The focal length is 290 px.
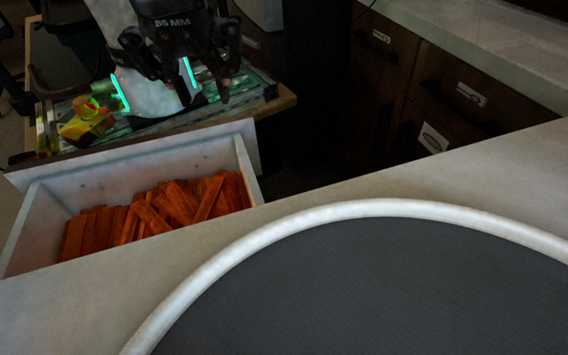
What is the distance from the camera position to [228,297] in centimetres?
23.5

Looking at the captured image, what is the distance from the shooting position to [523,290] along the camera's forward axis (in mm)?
225

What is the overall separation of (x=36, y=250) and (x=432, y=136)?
33.03 inches

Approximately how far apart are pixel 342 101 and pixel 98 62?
2.778 feet

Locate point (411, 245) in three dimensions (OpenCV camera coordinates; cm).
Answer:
(11.2, 6.0, 25.7)

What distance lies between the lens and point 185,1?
280mm

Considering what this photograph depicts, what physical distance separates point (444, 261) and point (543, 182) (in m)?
0.19

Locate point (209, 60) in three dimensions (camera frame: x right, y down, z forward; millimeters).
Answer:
(-85, -134, 336)

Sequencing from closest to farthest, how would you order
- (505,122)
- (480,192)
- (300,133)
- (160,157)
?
1. (480,192)
2. (160,157)
3. (505,122)
4. (300,133)

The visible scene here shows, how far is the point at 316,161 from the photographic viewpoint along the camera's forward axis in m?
1.61

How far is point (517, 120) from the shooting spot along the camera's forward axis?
0.53 m

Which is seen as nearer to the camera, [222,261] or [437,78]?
[222,261]

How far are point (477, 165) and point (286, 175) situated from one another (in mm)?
1227

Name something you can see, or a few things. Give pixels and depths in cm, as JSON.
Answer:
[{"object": "reddish-brown flat stick", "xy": [102, 239], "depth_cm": 47.7}, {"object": "closed drawer", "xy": [399, 46], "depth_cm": 78.2}]

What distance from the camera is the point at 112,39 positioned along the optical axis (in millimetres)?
521

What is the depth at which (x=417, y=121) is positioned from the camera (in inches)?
31.21

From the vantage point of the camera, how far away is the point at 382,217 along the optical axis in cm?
27.9

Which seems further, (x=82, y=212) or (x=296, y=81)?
(x=296, y=81)
